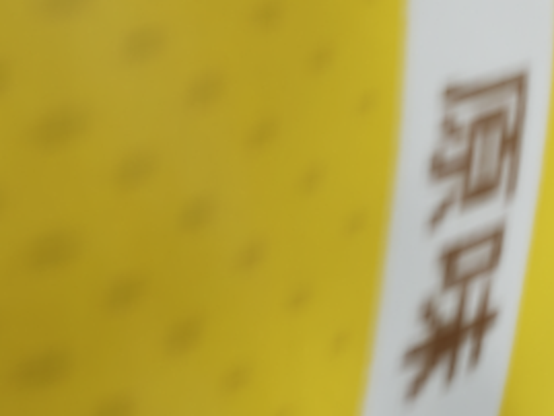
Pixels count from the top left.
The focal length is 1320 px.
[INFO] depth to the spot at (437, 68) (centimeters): 8.4
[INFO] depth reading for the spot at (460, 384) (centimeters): 9.5
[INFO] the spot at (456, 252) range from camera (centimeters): 9.0
